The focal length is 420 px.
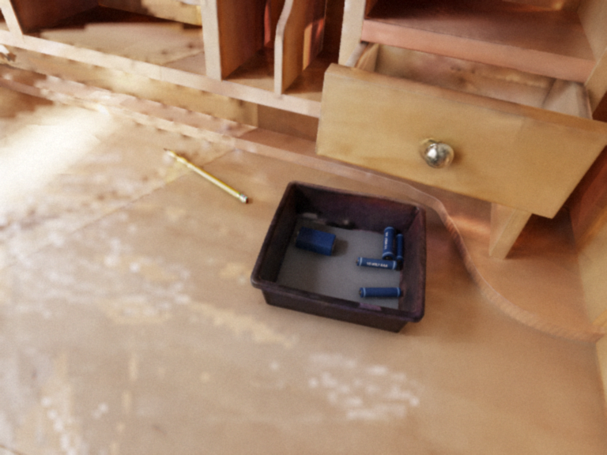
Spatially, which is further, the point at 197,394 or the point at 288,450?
the point at 197,394

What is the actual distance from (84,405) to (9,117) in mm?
535

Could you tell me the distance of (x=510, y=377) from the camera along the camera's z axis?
404 millimetres

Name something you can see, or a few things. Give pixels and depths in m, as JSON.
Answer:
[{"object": "black tray", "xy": [307, 272], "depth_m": 0.480}, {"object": "yellow pencil", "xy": [203, 173], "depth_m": 0.590}, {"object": "block battery", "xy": [318, 245], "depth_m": 0.492}]

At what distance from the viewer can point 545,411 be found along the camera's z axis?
0.383 metres

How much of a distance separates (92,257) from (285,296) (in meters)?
0.236

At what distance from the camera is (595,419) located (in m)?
0.380

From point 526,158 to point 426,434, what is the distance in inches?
9.68

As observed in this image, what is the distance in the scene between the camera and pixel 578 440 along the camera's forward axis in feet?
1.201

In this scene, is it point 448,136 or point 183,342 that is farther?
point 183,342

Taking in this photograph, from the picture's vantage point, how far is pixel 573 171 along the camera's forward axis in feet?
1.014

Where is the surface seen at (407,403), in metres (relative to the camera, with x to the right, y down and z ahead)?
(0.095, 0.161, 0.380)

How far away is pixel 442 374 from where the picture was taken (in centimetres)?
40.2

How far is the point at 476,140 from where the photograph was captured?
320 millimetres

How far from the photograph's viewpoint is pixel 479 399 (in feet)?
1.269

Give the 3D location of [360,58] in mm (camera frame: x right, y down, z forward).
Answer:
(51, -150, 369)

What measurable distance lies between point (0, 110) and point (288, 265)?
0.572m

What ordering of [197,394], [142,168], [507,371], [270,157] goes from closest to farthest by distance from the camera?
[197,394] → [507,371] → [142,168] → [270,157]
